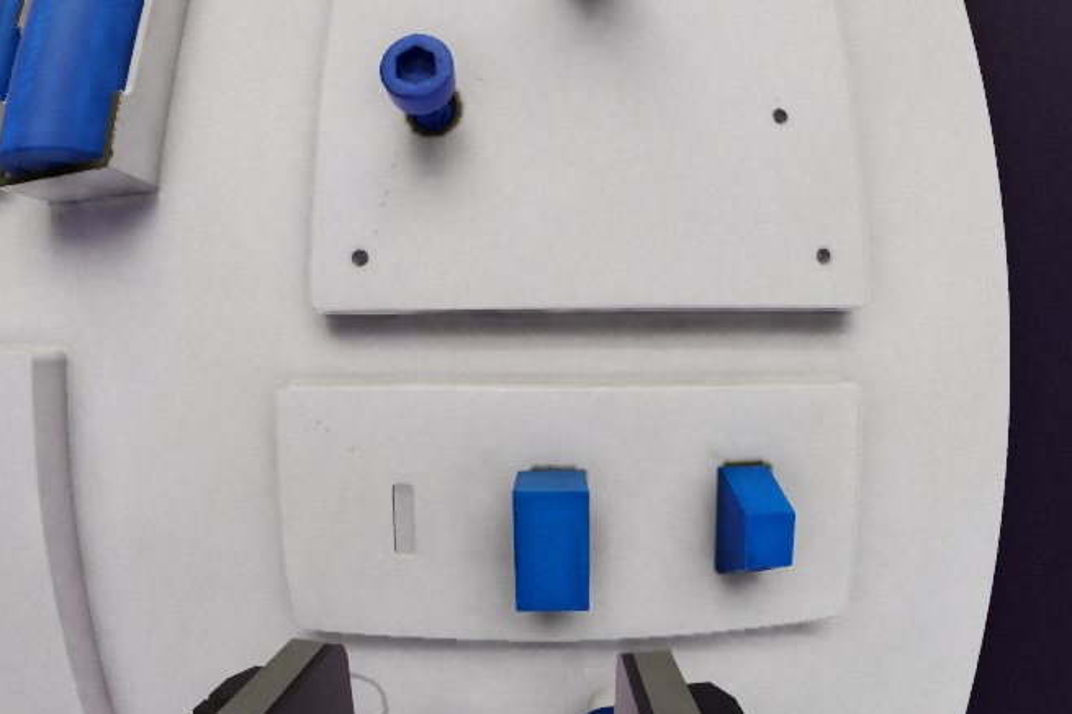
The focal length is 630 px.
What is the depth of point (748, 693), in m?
0.122
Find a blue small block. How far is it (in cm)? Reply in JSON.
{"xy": [765, 513], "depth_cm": 9.8}
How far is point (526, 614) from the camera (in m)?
0.113
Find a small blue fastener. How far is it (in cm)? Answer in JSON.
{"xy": [403, 76], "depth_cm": 10.0}
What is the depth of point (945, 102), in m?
0.125
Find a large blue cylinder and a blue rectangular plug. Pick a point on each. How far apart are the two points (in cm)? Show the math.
Large blue cylinder: at (72, 102), depth ~ 9.5 cm
Blue rectangular plug: at (560, 536), depth ~ 9.7 cm
Offset in the image plane ~ 12.7 cm
Depth offset = 9.7 - 9.5 = 0.2 cm
Straight-line distance = sqrt(offset in the image plane**2 + depth offset**2) = sqrt(12.7**2 + 0.2**2) = 12.7 cm
